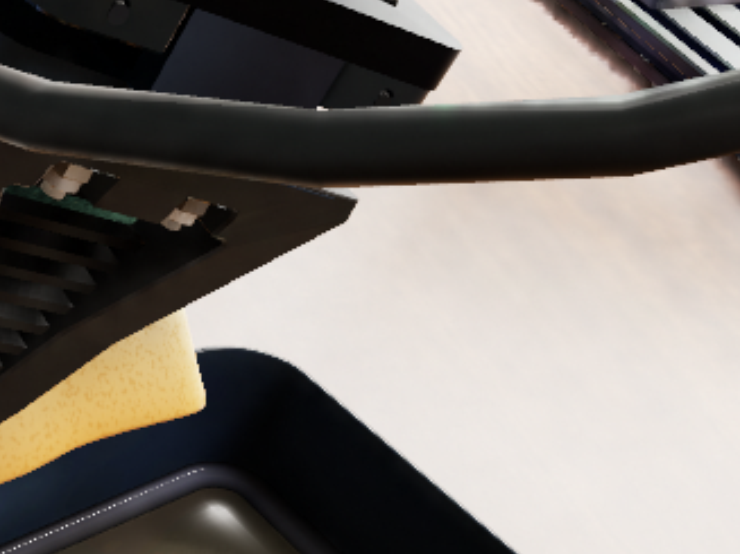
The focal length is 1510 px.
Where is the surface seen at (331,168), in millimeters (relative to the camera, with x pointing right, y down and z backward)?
(-3, -8, -109)

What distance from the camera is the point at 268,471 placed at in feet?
1.262

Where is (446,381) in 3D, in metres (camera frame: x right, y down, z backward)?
(0.022, 0.031, -0.453)

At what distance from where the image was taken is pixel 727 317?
50.3 cm

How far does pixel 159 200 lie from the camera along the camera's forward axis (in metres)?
0.211

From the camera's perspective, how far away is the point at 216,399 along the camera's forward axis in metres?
0.381

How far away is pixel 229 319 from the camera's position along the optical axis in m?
0.461

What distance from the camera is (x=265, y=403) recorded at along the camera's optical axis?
380 mm

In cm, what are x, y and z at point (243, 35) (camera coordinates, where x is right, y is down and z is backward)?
(-1.6, -3.0, -19.1)

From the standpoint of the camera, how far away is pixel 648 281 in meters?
0.513

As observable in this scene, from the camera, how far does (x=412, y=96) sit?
211 millimetres

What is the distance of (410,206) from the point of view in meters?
0.530
